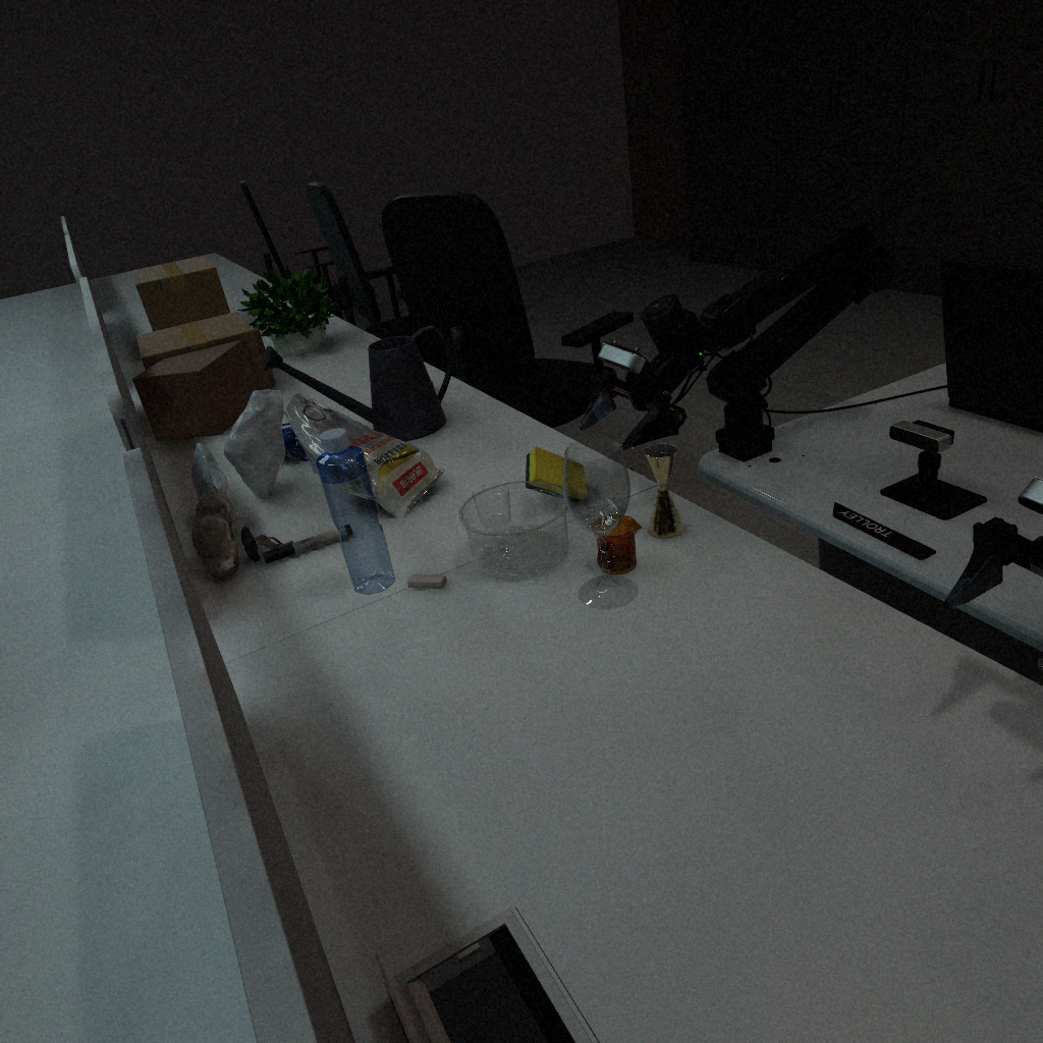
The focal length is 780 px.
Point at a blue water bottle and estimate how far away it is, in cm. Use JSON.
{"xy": [358, 536], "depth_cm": 103.5}
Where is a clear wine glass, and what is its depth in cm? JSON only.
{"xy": [584, 479], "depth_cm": 88.7}
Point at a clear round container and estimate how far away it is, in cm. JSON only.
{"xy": [524, 541], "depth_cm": 102.9}
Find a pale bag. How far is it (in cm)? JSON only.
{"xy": [252, 459], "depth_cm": 136.6}
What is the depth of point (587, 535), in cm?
113.7
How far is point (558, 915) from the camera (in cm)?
62.5
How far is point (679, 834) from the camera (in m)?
0.673
